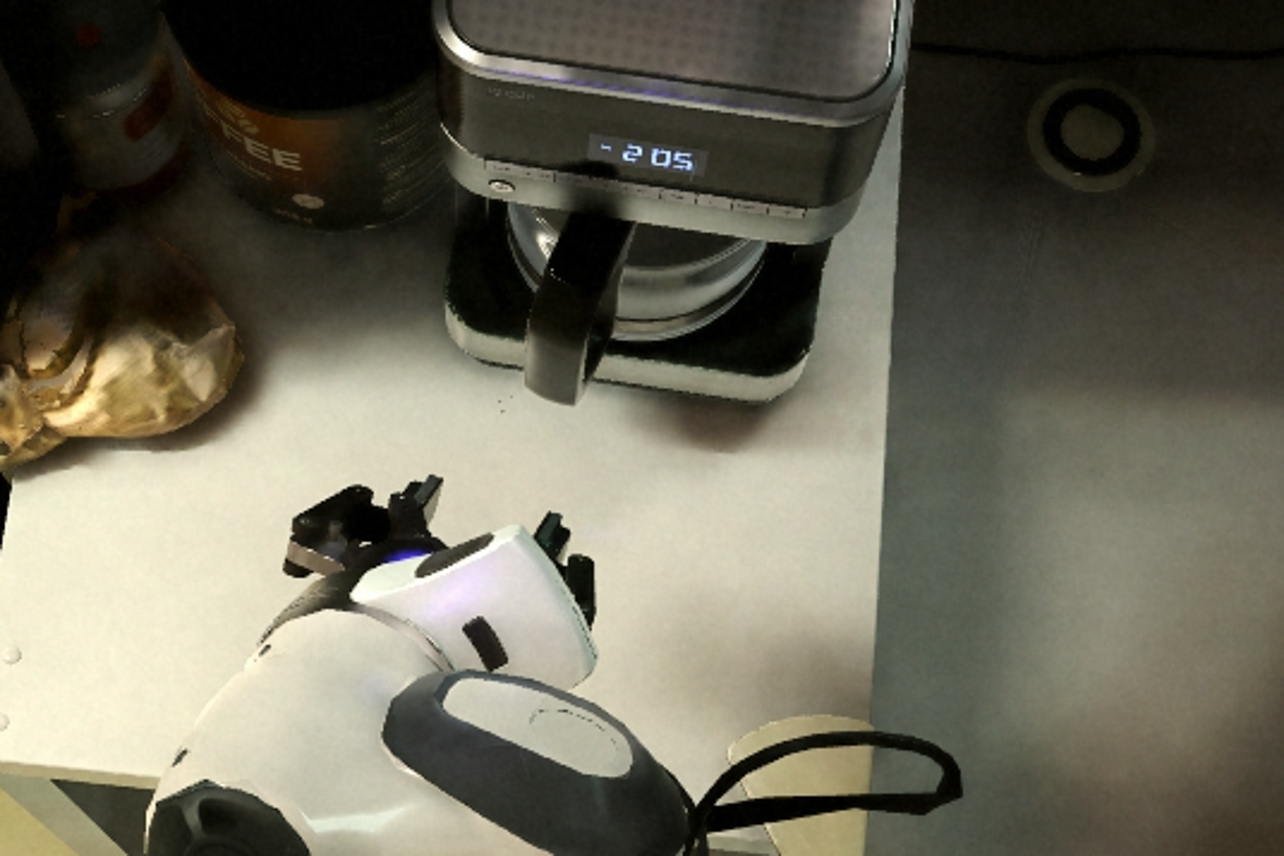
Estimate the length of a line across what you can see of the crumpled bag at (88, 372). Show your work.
True size ≈ 15.0 cm
Edge pixels: (16, 467), (181, 251)
Size in the image = √((181 - 16)² + (467 - 251)²) = 272 px
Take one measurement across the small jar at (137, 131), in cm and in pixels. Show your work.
True size ≈ 8.5 cm
Edge pixels: (45, 161), (188, 115)
Size in the image = √((188 - 45)² + (161 - 115)²) = 150 px
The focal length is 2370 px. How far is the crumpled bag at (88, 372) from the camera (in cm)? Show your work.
Depth = focal length × true size / size in the image = 2370 × 15.0 / 272 = 130.7 cm
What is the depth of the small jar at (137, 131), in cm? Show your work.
Depth = focal length × true size / size in the image = 2370 × 8.5 / 150 = 134.3 cm
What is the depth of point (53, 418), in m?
1.291
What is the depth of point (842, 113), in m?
0.976
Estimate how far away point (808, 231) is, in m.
1.084
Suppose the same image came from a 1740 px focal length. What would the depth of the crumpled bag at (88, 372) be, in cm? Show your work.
Depth = focal length × true size / size in the image = 1740 × 15.0 / 272 = 96.0 cm
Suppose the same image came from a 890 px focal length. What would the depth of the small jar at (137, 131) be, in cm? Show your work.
Depth = focal length × true size / size in the image = 890 × 8.5 / 150 = 50.4 cm
